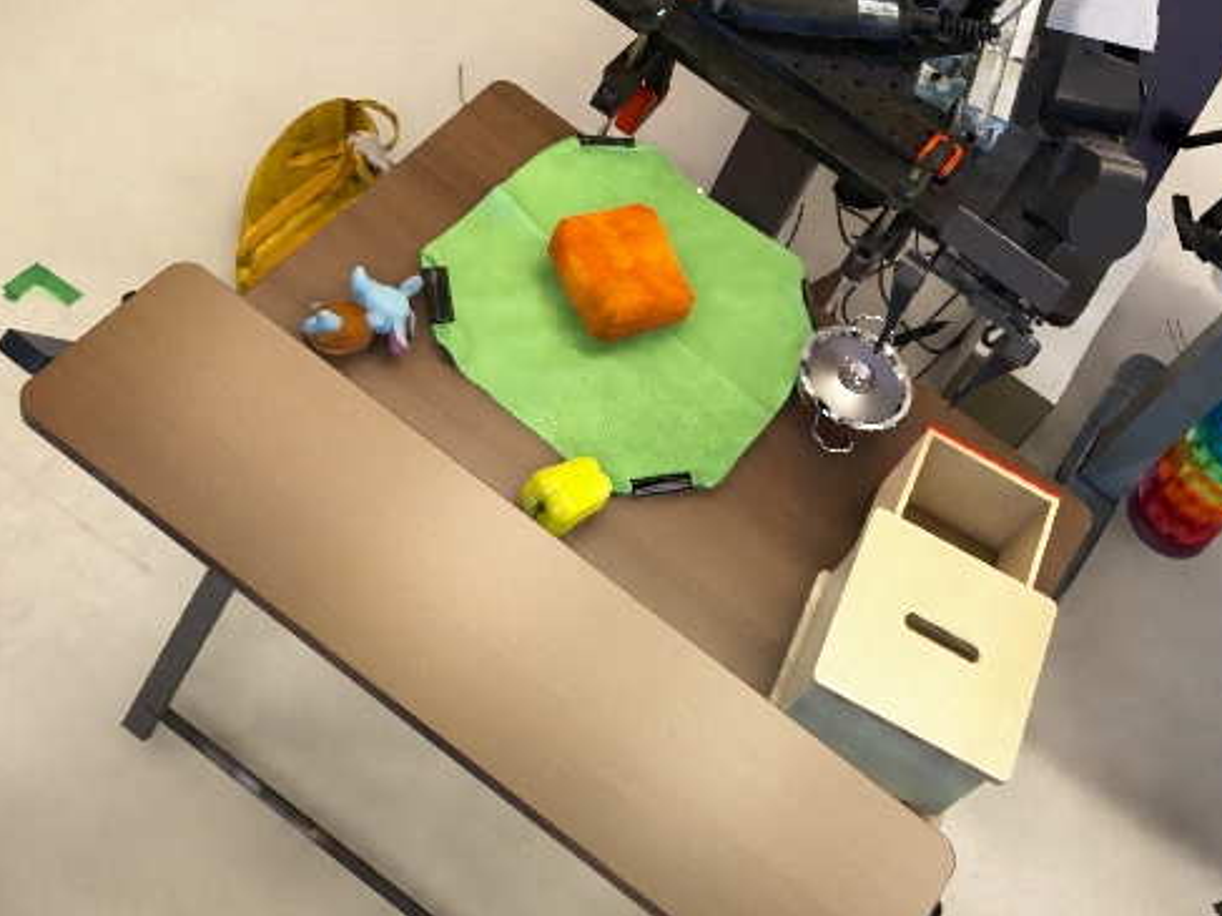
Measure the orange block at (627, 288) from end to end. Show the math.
Real size ≈ 10.3 cm
Endpoints: (594, 213), (646, 330)
Size in the image = √((646 − 594)² + (330 − 213)²) = 128 px
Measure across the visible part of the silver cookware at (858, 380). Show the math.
Real size ≈ 9.8 cm
Endpoints: (813, 335), (899, 421)
Size in the image = √((899 − 813)² + (421 − 335)²) = 122 px
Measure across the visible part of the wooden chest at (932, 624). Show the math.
Real size ≈ 16.7 cm
Endpoints: (834, 569), (1035, 683)
Size in the image = √((1035 − 834)² + (683 − 569)²) = 231 px
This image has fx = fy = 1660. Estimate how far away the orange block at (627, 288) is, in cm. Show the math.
Distance = focal length × real size / size in the image = 1660 × 10.3 / 128 = 133.6 cm
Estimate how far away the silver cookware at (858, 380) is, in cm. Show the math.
Distance = focal length × real size / size in the image = 1660 × 9.8 / 122 = 133.3 cm
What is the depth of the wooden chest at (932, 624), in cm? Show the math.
Distance = focal length × real size / size in the image = 1660 × 16.7 / 231 = 120.0 cm
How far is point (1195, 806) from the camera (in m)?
2.067
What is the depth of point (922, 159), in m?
1.375
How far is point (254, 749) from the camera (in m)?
1.744
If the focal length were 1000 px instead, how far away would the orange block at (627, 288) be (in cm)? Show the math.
Distance = focal length × real size / size in the image = 1000 × 10.3 / 128 = 80.5 cm
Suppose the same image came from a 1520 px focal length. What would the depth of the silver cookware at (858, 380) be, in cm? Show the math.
Distance = focal length × real size / size in the image = 1520 × 9.8 / 122 = 122.1 cm
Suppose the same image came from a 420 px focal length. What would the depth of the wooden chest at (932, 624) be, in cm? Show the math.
Distance = focal length × real size / size in the image = 420 × 16.7 / 231 = 30.4 cm
